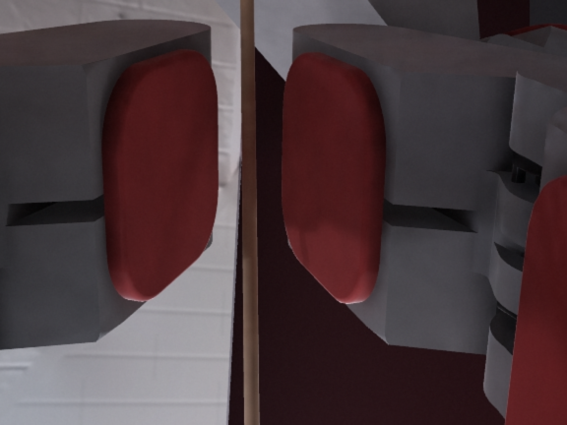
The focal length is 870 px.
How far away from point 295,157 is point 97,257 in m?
0.04

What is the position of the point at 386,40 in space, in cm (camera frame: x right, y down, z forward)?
(1.4, -2.4, 12.1)

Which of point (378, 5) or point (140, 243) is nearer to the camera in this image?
point (140, 243)

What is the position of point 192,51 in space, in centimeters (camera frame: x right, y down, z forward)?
(-1.2, -2.2, 11.8)

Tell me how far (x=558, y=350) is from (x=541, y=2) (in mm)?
230

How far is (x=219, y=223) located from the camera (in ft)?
5.05

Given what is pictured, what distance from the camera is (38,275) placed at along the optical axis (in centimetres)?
10.3

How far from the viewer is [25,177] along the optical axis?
0.10 meters

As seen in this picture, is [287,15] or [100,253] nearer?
[100,253]

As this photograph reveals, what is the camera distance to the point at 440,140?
0.323 ft

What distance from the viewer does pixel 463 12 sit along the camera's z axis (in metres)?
0.16

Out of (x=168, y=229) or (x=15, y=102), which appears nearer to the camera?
(x=15, y=102)

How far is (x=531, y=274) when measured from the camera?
0.07 meters

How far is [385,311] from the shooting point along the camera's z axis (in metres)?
0.11

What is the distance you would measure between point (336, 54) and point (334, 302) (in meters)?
1.54

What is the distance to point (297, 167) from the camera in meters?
0.12

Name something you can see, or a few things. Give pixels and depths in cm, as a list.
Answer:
- single bamboo skewer (249,238): 12.2 cm

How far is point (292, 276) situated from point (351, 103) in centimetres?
150.9
